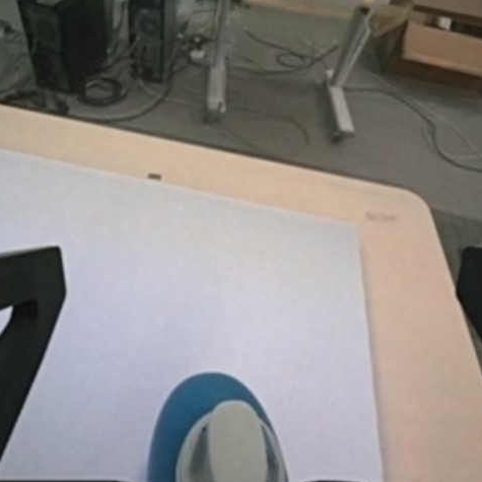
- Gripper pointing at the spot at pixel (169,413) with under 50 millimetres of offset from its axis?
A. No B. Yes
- A.
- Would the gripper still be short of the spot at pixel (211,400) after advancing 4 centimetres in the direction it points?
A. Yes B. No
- B.
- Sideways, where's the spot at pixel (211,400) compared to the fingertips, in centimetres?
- Left 1.3 centimetres
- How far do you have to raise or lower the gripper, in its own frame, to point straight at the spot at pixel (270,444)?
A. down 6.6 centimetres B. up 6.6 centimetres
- A.
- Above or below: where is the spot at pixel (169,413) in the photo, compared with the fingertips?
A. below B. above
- A.
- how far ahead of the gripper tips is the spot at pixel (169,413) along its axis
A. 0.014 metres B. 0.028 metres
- B.
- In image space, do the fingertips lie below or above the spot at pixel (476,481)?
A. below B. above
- B.
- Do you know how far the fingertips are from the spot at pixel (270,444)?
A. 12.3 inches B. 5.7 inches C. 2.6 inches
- C.
